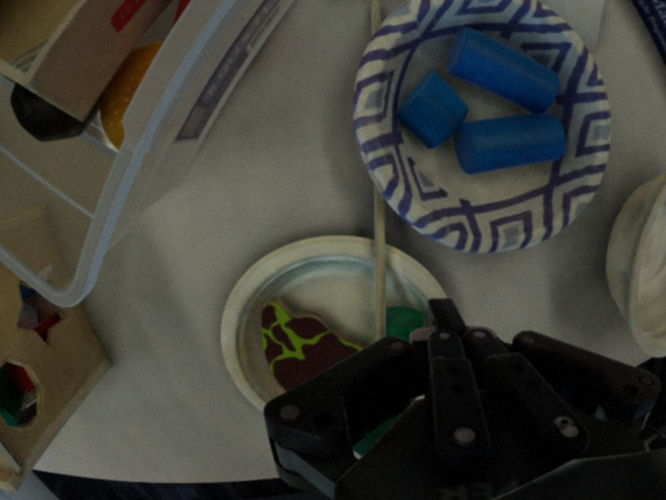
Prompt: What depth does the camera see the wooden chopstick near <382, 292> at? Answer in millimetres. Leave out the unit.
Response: 189

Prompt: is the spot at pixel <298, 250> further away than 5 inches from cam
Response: Yes.

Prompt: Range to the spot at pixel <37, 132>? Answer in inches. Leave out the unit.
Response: 5.6

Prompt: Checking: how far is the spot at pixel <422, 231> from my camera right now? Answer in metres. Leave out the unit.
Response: 0.170

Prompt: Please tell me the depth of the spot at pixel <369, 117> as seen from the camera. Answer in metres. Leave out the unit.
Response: 0.153

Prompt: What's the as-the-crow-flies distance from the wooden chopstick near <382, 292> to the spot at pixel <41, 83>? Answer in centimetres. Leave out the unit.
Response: 19.3

